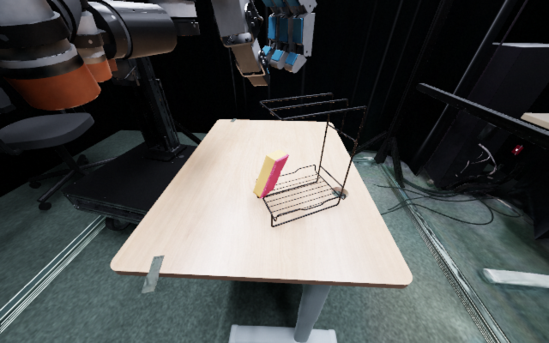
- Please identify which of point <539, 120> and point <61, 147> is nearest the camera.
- Point <539, 120>.
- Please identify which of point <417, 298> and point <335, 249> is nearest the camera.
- Point <335, 249>.
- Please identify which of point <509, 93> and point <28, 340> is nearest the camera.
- Point <28, 340>.
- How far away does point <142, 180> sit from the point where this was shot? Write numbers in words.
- Nine hundred eighty-three millimetres.
